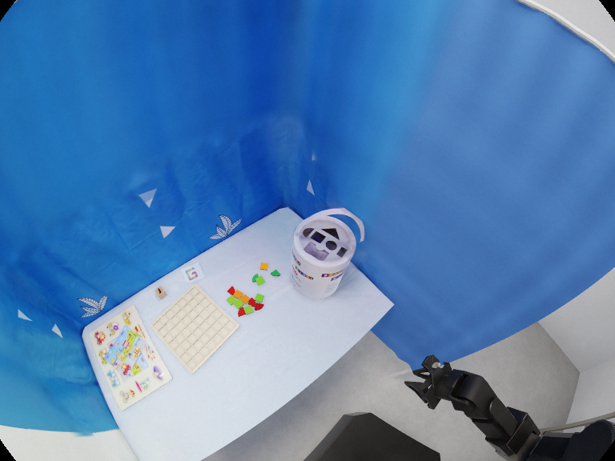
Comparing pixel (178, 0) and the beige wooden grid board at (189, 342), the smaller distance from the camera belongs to pixel (178, 0).
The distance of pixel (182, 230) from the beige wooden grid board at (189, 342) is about 13.9 inches.
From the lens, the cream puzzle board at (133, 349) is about 24.4 inches away.
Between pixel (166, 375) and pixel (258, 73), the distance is 35.2 inches.
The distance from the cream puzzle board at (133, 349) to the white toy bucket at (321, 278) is 25.4 inches.
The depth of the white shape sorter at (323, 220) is 30.3 inches.
